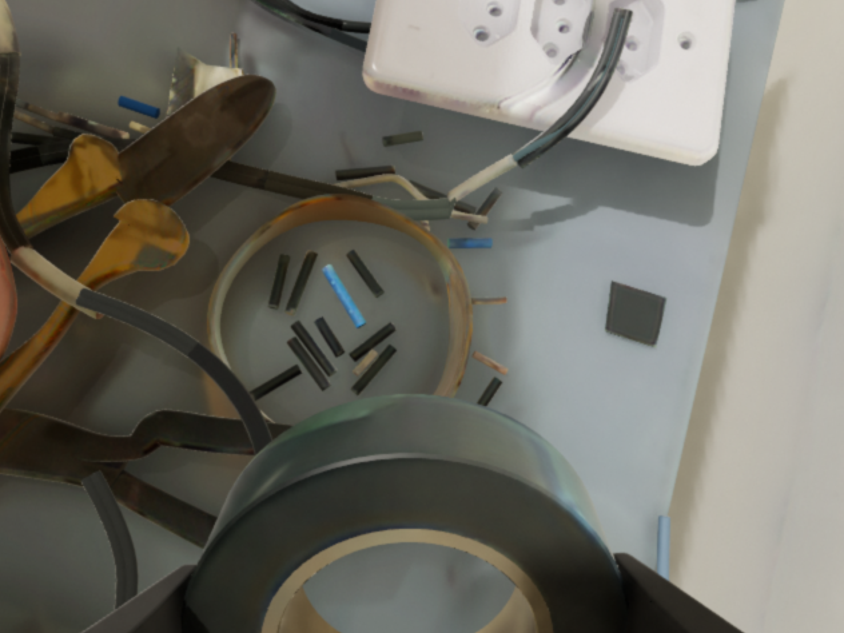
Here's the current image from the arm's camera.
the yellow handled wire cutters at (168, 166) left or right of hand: left
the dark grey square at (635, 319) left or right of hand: right
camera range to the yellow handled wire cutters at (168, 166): 8.5 inches
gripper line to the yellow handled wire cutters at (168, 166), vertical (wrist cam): 1.9 inches up
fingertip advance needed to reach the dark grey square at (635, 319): 5.6 inches
